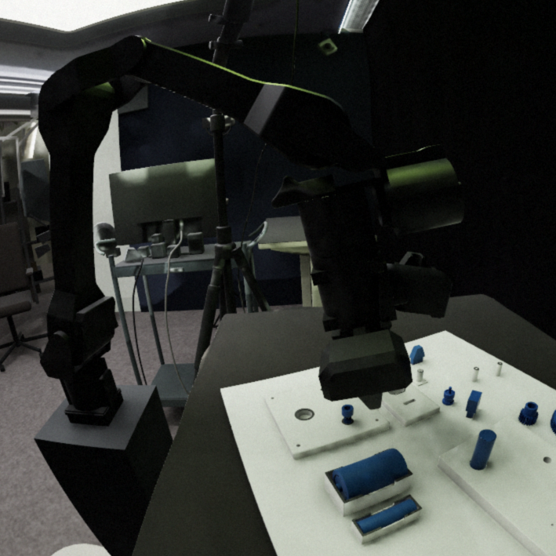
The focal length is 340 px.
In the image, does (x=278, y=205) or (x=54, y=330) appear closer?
(x=278, y=205)

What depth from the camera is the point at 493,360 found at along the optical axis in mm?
425

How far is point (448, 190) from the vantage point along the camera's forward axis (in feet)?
0.751

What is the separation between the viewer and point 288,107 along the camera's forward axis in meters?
0.230

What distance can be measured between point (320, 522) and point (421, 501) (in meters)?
0.088

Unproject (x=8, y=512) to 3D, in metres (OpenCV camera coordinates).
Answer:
(-1.171, 1.004, 0.908)

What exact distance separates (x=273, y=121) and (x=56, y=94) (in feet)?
0.700

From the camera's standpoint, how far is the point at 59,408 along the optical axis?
1.303 ft

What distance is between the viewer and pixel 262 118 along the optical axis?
238 mm

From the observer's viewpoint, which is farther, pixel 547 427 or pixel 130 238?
pixel 130 238

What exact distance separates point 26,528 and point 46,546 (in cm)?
15.0

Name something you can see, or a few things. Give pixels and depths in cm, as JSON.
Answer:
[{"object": "cart", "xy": [172, 385], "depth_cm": 163.7}, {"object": "large blue cylinder", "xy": [389, 465], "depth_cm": 24.7}, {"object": "blue short cylinder", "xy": [486, 441], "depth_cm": 22.7}]

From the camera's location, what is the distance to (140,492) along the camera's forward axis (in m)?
0.353

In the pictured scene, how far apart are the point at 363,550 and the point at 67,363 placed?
34.2cm

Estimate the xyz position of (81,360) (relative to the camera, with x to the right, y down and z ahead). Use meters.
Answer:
(-0.218, 0.091, 0.332)

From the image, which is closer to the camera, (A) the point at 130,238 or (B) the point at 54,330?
(B) the point at 54,330

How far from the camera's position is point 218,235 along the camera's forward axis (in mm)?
782

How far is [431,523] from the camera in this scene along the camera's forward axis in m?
0.208
